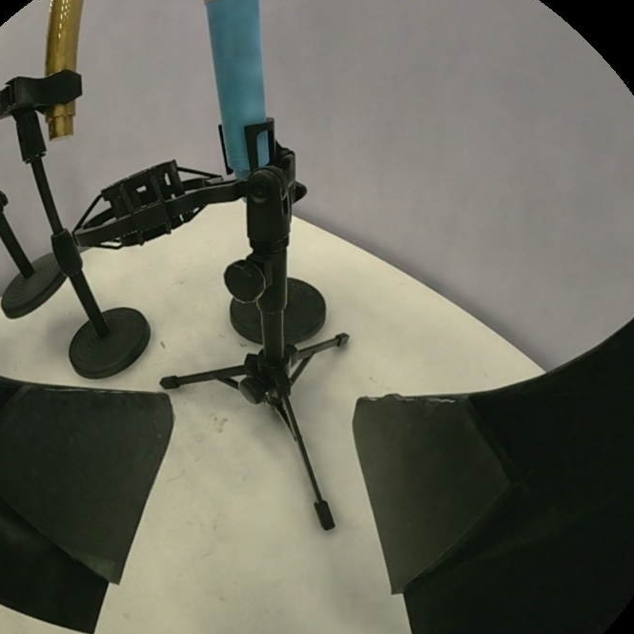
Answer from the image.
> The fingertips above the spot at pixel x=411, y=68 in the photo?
No.
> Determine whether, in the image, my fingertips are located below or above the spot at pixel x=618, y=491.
Above.
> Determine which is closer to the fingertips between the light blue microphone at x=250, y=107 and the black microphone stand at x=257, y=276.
The black microphone stand.
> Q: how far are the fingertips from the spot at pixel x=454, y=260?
38.5cm.
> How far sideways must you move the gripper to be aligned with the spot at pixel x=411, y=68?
17.1cm right.
